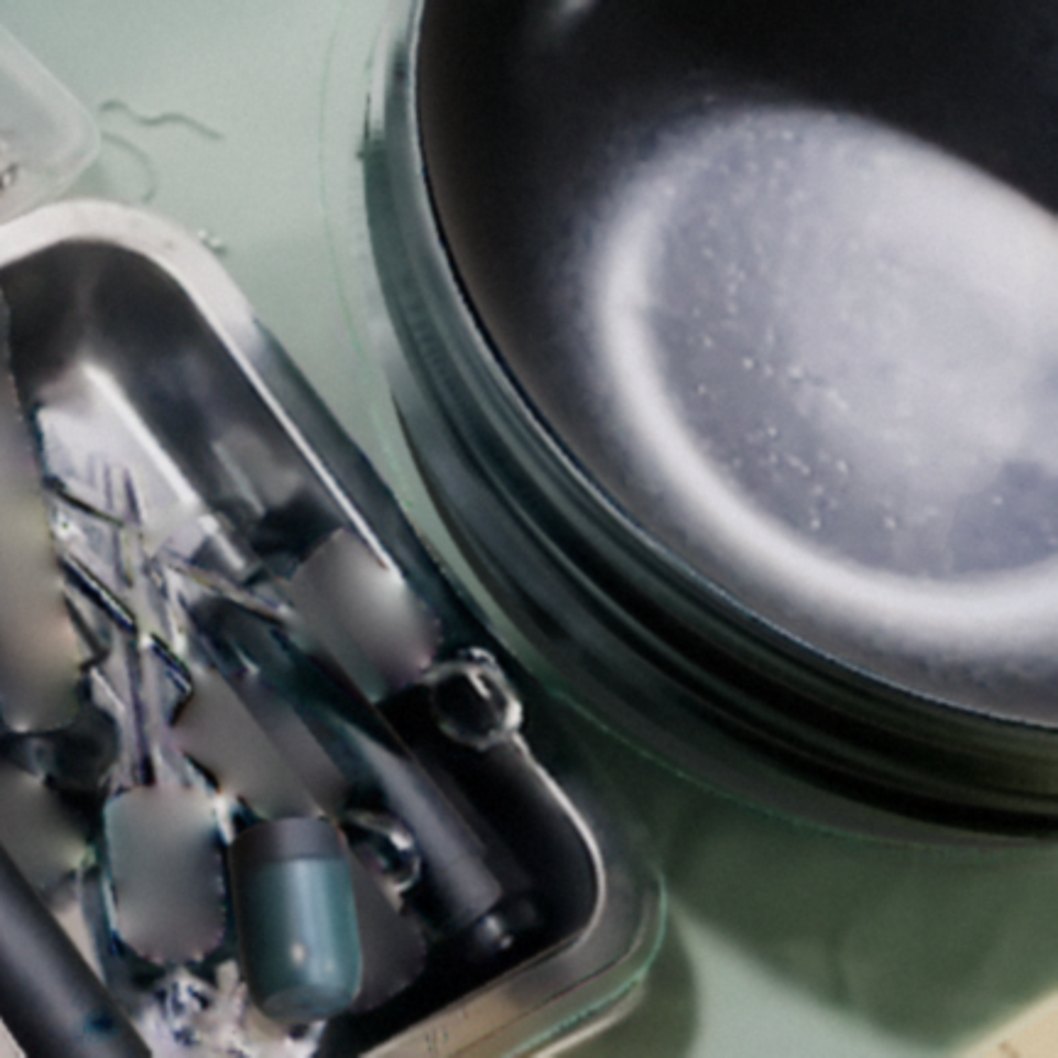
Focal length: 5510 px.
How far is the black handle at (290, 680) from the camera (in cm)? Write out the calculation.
Actual span ≈ 12.5 cm
Edges: (178, 530), (473, 923)
Apparent span = √((473 − 178)² + (923 − 530)²) = 491 px
Depth = focal length × actual span / apparent span = 5510 × 12.5 / 491 = 140.3 cm
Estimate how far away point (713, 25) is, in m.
1.49
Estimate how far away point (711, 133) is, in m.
1.48
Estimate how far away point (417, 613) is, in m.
1.41
